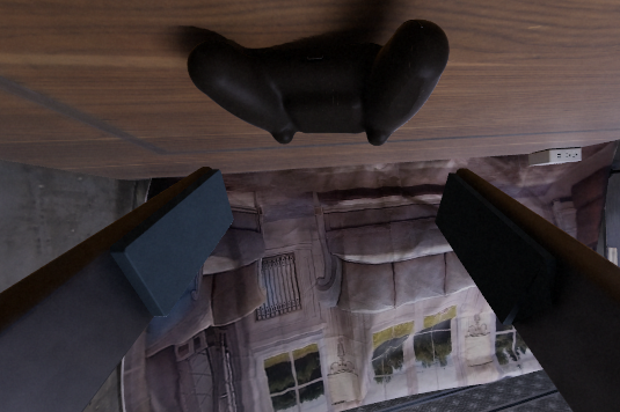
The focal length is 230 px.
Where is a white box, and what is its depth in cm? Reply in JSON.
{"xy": [554, 157], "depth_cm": 77.7}
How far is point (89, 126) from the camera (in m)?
0.27
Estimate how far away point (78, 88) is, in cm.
19.3
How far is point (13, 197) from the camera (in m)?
0.38
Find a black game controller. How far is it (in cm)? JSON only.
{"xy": [366, 95], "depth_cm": 16.2}
